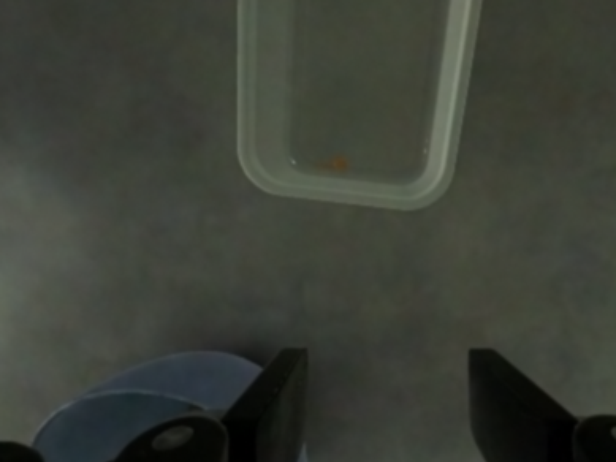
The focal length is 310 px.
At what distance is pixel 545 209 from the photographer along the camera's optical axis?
163mm

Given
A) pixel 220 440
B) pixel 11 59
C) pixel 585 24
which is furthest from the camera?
pixel 11 59

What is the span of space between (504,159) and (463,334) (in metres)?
0.119

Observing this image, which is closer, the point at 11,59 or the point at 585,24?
the point at 585,24

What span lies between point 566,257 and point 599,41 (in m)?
0.124

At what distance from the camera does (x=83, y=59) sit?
222 mm

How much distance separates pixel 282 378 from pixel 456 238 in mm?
157

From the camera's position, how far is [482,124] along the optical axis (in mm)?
163

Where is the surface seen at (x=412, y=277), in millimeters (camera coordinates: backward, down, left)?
(-196, 31, -72)

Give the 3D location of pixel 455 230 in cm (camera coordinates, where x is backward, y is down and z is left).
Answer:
(-18.1, 0.0, -9.6)

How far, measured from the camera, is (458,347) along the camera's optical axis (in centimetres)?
19.8

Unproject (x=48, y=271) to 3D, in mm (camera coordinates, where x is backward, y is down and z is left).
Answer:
(-269, 28, 174)

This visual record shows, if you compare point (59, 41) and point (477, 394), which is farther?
point (59, 41)

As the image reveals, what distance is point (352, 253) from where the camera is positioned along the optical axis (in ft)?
0.668

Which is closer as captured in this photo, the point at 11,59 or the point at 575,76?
the point at 575,76

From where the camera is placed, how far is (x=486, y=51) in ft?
0.507

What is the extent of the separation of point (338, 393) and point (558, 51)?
0.858 feet

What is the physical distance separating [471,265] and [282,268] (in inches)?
4.93

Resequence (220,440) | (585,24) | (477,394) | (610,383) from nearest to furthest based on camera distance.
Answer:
(220,440)
(477,394)
(585,24)
(610,383)

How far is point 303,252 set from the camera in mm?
213

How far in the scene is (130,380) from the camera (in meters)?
0.178

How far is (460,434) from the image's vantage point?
0.212 metres

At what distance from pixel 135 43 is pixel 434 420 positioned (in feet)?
1.038
